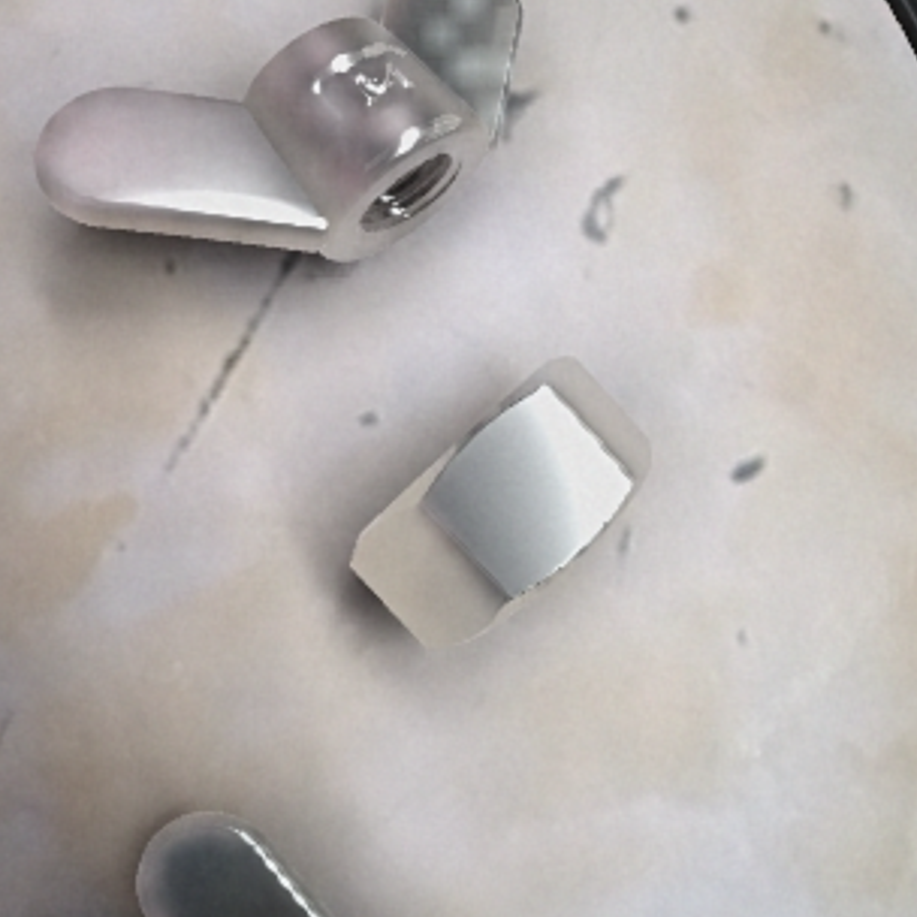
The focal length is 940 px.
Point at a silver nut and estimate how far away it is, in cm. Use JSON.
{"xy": [511, 532], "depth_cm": 6.8}
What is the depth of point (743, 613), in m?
0.091
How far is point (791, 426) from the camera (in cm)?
9.2
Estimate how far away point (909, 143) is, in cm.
9.3
